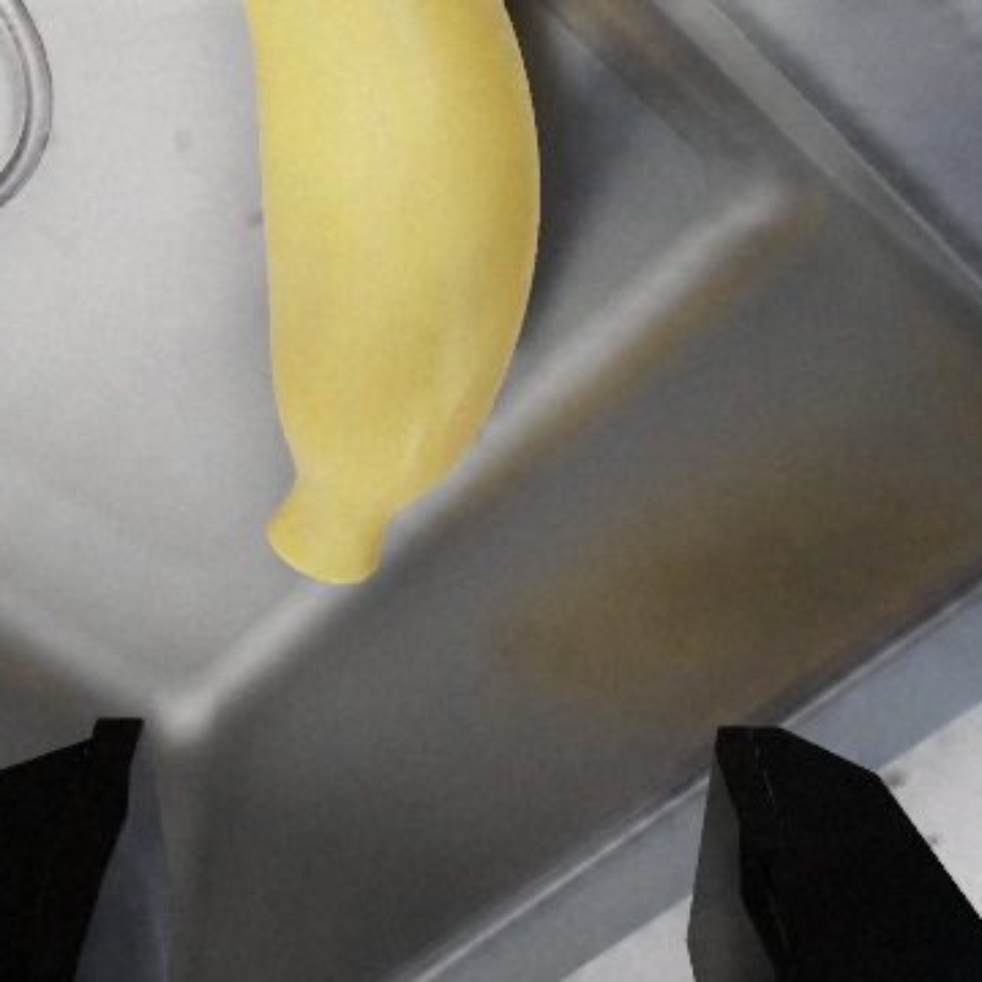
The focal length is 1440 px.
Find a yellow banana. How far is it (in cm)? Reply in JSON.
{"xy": [410, 91], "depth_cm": 15.2}
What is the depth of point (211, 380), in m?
0.207
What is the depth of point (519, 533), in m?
0.206
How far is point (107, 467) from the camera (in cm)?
21.6
